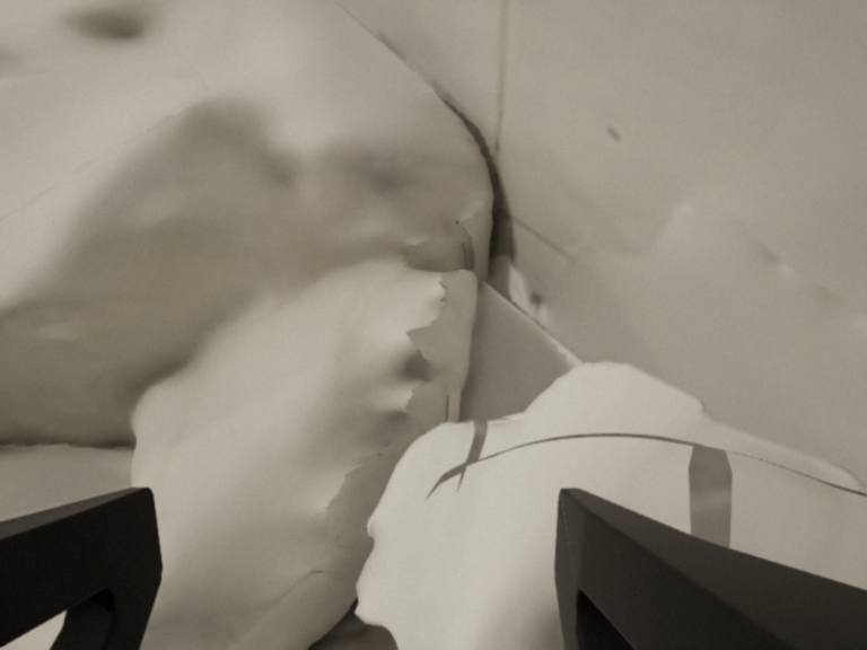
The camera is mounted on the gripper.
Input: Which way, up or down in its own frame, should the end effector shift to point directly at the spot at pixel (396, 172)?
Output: up
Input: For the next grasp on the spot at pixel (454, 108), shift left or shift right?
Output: right
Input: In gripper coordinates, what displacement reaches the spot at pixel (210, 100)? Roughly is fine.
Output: 9 centimetres left / 5 centimetres up / 25 centimetres forward
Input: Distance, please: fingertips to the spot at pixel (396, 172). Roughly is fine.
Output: roughly 29 centimetres
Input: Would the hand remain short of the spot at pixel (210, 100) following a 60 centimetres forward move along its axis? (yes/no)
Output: no
